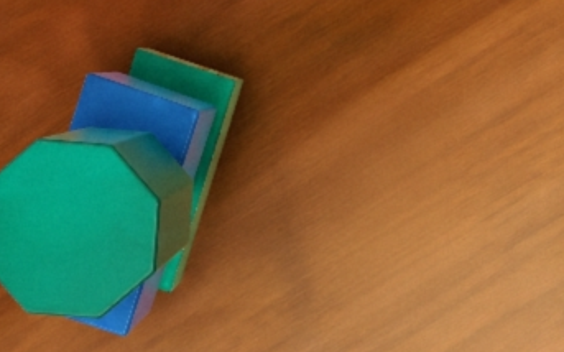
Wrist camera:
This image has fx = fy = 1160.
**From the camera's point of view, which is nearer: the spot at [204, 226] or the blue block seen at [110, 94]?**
the blue block seen at [110, 94]

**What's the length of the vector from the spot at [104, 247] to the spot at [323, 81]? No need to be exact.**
4 inches

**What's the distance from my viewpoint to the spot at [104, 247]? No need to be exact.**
10 inches

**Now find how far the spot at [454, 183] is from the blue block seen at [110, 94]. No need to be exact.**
4 inches

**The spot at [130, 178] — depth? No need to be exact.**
10 inches

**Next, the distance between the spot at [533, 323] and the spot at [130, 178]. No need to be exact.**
5 inches

